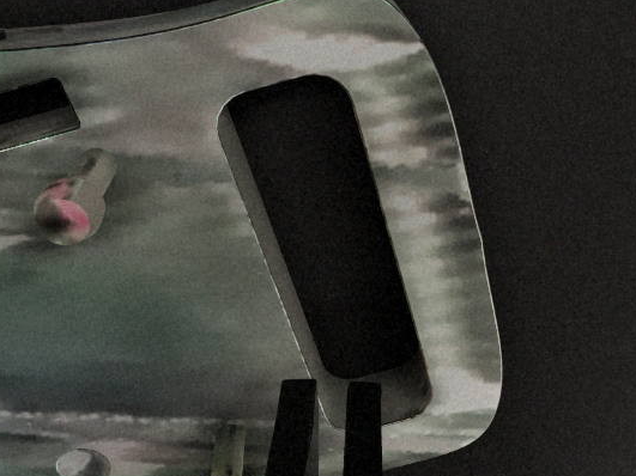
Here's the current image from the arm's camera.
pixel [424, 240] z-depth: 15.6 centimeters.
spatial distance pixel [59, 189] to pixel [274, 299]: 5.8 centimeters.
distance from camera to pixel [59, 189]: 12.1 centimeters.
